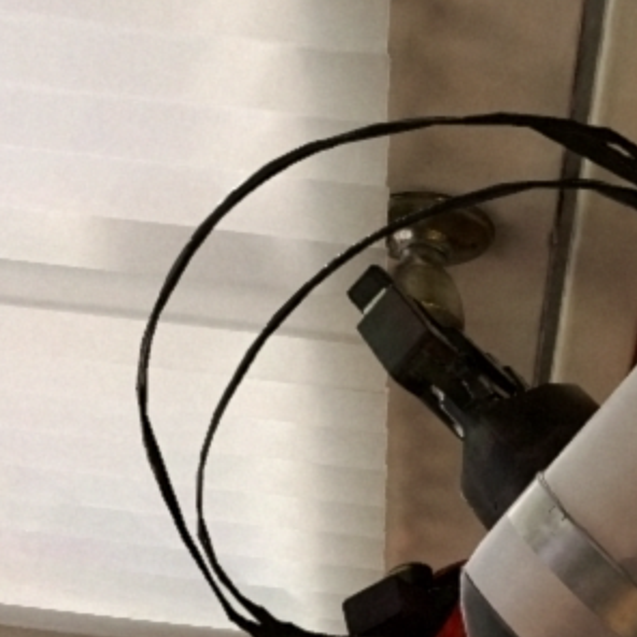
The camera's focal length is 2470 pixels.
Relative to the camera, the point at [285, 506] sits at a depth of 1.5 m.
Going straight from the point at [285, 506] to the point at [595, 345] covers 0.3 m.
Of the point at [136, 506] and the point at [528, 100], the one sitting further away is the point at [136, 506].
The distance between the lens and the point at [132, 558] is 1.6 m.
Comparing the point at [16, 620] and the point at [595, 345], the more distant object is the point at [16, 620].
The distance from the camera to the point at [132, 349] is 1.3 m.
